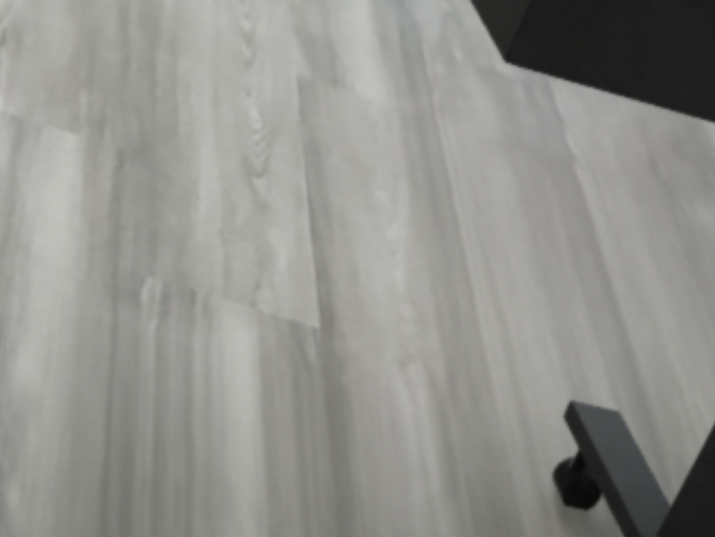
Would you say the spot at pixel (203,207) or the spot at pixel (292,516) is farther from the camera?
the spot at pixel (203,207)

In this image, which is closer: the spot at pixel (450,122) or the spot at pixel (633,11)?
the spot at pixel (633,11)

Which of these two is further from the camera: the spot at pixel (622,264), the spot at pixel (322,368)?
the spot at pixel (622,264)

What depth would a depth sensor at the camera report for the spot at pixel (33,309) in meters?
2.83 metres

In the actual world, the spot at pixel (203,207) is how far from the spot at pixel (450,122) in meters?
0.70 metres

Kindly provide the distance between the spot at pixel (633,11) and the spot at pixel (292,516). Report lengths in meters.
0.85 metres

